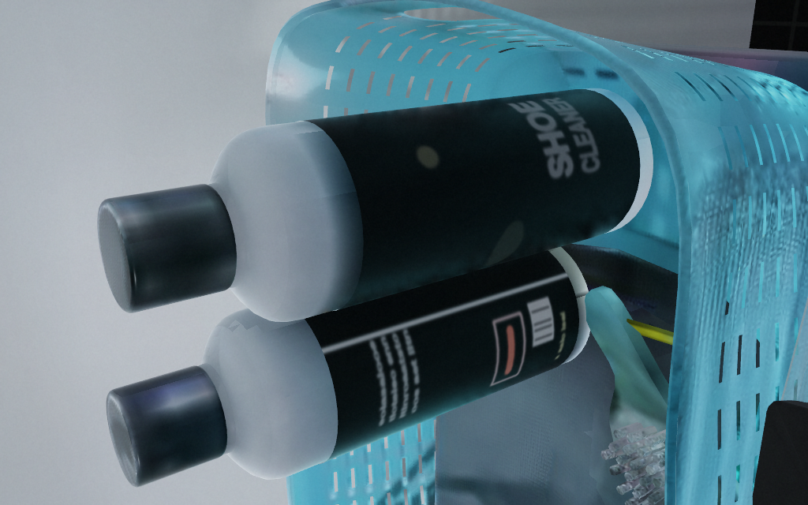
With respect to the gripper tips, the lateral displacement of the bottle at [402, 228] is 4 millimeters right.
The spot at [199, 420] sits 125 millimeters from the gripper's fingertips.
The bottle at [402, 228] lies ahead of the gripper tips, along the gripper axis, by 108 millimeters.
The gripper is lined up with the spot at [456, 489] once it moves 28 millimeters right and 160 millimeters down.
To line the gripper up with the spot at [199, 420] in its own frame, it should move 50 millimeters left and 54 millimeters down.
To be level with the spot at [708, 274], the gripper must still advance 74 millimeters.
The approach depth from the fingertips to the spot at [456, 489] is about 220 millimeters.
